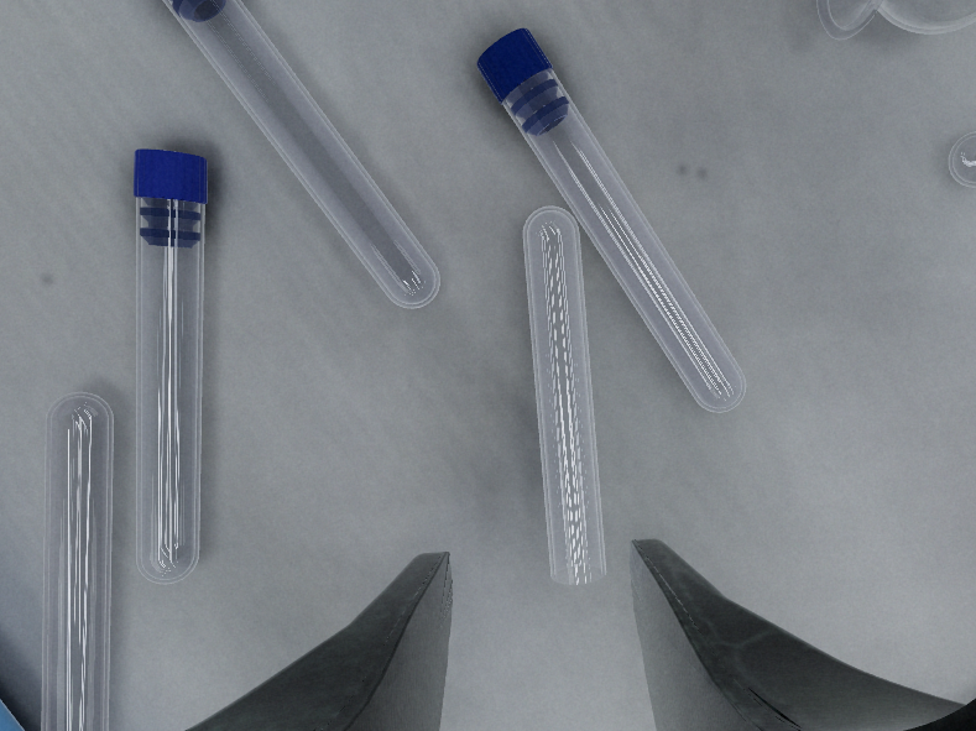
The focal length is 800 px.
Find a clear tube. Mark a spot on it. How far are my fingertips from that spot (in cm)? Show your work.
Where the fingertips would meet: at (544, 536), depth ≈ 14.1 cm
Clear tube: at (179, 473), depth ≈ 16.0 cm
Ahead = object depth - fingertip depth = 16.0 - 14.1 = 1.9 cm
Right of the fingertips ≈ -7.4 cm
Down from the fingertips ≈ -0.9 cm
Total distance = √(ahead² + right² + down²) = √(1.9² + (-7.4)² + (-0.9)²) = 7.7 cm
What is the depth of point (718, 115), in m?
0.170
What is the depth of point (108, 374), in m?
0.167
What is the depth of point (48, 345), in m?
0.166
